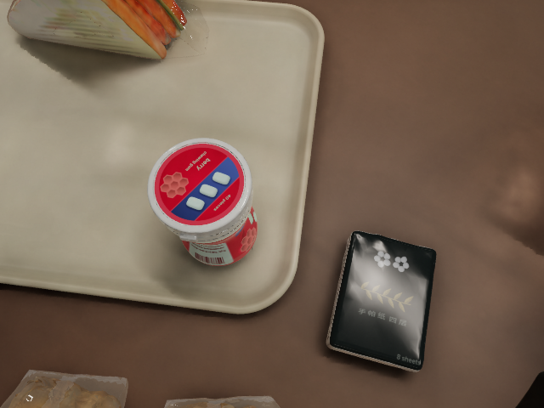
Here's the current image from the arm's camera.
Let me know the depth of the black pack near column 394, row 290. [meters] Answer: 0.245
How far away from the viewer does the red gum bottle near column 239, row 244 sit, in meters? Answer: 0.254
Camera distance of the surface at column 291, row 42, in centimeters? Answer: 34.7
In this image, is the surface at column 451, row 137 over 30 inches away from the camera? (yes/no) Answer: no
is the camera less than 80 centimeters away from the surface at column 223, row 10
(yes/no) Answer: yes
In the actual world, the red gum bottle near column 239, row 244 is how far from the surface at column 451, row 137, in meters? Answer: 0.189
